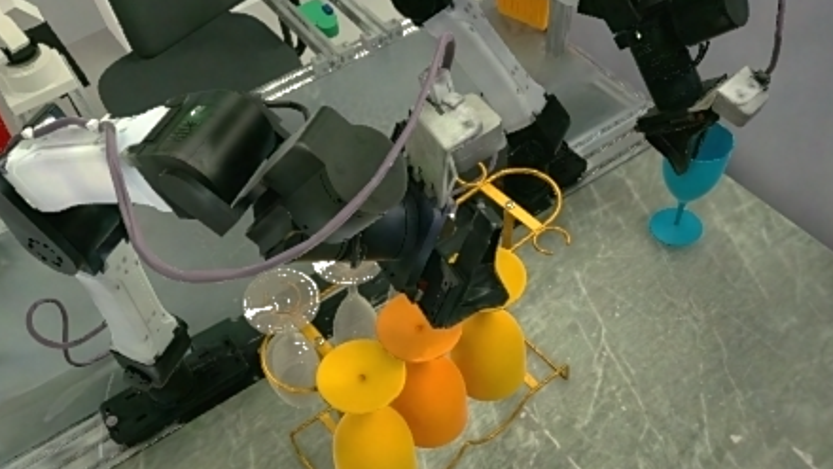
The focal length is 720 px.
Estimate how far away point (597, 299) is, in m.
1.028
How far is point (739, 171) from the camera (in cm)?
115.8
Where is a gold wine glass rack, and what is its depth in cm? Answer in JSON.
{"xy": [502, 199], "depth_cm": 70.7}
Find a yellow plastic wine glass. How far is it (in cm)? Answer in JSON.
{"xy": [373, 434], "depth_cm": 65.0}
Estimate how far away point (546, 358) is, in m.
0.977
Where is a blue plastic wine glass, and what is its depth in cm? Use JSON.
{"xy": [686, 186], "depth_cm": 95.4}
